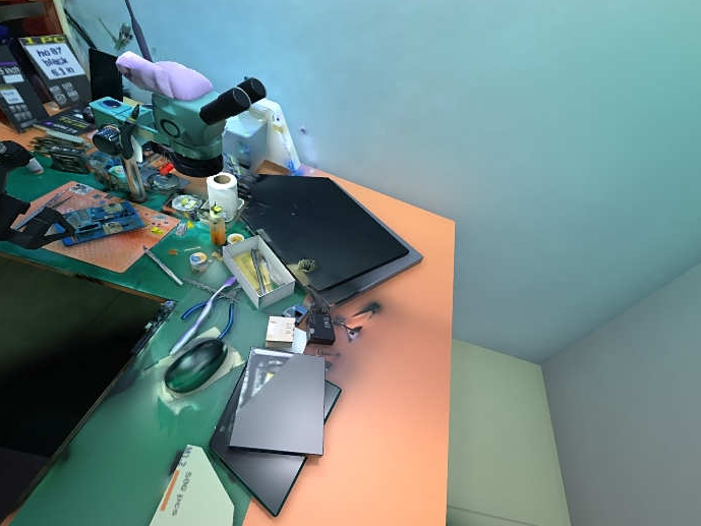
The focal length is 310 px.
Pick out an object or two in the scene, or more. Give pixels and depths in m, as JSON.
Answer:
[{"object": "flat grey screen", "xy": [269, 386], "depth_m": 0.619}, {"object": "blue board holder", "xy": [95, 228], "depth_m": 0.779}, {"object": "microscope", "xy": [178, 133], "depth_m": 0.639}, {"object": "black monitor", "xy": [328, 223], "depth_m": 0.896}, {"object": "orange mat", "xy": [121, 245], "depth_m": 0.784}]

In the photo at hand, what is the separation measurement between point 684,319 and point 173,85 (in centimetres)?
163.5

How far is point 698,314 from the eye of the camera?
0.887 meters

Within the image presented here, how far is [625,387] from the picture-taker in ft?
3.628

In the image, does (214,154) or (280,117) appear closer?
(214,154)

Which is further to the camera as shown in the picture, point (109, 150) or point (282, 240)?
point (282, 240)

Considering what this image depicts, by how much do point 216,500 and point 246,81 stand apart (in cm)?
67.3

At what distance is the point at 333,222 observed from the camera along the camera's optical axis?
0.903 meters

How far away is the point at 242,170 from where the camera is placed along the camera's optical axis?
929mm

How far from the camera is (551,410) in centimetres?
147.9

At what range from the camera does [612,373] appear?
1175 mm

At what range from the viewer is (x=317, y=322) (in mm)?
721

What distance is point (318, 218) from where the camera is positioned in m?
0.901

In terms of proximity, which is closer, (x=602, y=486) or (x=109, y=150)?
(x=109, y=150)

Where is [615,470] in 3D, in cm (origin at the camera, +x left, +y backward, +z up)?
(-102.5, -107.4, -79.2)

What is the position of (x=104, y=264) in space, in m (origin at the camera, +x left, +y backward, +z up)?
(0.474, -0.751, 0.009)

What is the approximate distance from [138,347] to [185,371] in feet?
0.379

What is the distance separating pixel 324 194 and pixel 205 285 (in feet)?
1.326
